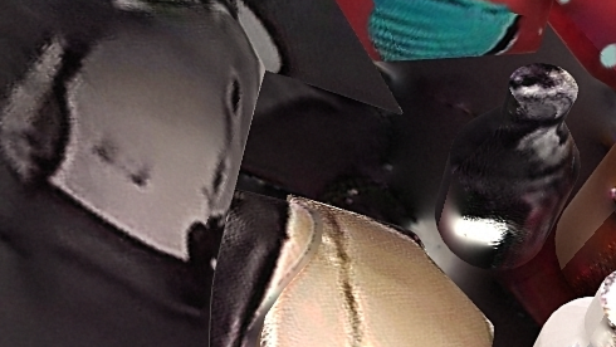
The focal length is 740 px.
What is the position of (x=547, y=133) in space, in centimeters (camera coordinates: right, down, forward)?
(9.2, -1.5, 27.9)

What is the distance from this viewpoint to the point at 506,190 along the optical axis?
287 mm

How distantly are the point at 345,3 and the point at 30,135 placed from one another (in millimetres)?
129

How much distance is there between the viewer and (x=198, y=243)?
246 millimetres

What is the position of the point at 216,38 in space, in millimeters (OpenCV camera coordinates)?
(-33, -49, 283)

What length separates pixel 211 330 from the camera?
0.818 ft

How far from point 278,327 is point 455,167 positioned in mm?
104

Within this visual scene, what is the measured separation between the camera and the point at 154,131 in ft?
0.85

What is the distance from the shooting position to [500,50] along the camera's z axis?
289mm

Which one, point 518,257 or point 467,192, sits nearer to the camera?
point 467,192

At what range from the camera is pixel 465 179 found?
0.29 m

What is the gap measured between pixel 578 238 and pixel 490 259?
3.8cm

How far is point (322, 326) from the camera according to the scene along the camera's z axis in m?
0.24

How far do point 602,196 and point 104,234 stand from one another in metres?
0.19

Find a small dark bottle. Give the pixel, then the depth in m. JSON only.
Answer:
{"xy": [506, 177], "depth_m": 0.286}

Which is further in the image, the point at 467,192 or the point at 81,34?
the point at 467,192

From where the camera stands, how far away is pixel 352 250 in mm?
268
